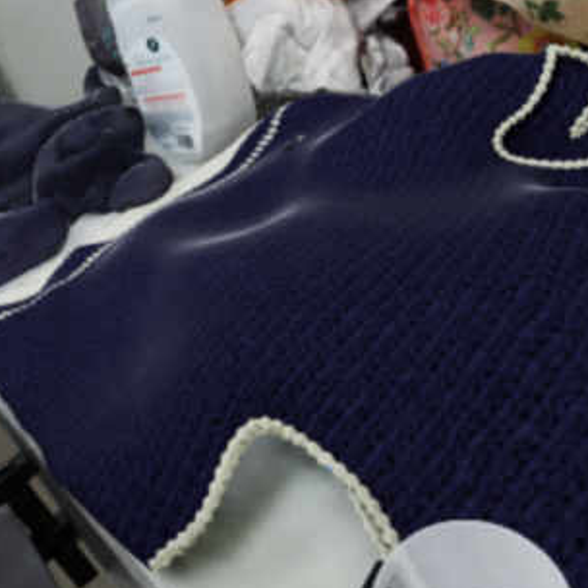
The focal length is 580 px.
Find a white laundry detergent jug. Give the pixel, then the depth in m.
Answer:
[171,45], 0.616 m

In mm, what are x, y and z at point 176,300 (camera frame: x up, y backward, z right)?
(-4, -401, -84)

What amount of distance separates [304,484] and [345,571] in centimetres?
5.1

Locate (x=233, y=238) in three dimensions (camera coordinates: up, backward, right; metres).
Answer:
(0.043, -0.432, -0.048)

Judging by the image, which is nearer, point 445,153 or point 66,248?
point 445,153

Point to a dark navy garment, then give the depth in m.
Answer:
(80, 153), 0.660 m

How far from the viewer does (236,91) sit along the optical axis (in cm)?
66.2

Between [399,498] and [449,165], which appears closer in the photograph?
[399,498]

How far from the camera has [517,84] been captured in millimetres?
444

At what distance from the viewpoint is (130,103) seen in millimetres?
862

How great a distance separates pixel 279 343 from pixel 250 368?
0.068 ft

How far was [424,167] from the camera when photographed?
0.45m

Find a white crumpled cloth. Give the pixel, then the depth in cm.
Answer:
(323,55), 68.0 cm

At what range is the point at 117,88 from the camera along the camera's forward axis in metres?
0.81

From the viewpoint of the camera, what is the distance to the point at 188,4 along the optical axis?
0.60m

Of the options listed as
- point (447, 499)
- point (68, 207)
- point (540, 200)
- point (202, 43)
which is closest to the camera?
point (447, 499)

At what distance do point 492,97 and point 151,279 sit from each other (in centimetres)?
29.2

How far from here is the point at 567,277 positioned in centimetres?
30.5

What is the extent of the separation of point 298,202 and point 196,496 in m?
0.27

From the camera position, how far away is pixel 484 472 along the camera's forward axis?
26.9cm
